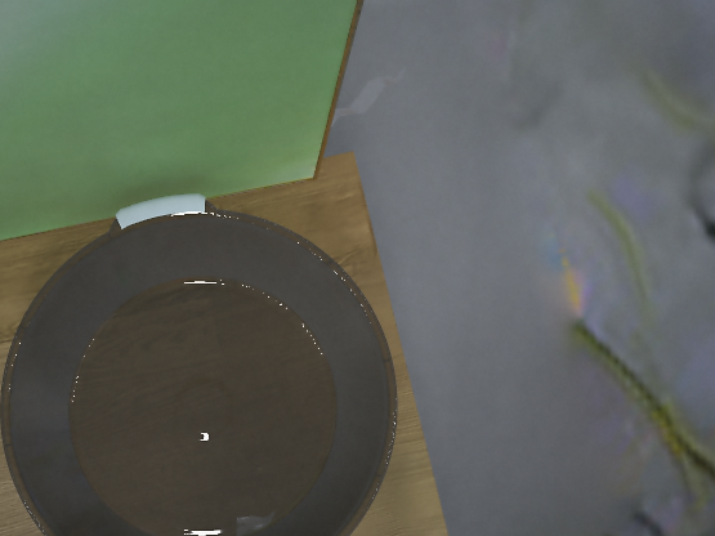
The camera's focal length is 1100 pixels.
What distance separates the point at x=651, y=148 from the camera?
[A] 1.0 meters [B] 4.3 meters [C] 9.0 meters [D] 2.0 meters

D

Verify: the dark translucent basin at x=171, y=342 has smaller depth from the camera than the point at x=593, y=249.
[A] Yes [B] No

A

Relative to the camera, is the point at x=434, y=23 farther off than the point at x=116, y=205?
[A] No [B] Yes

B

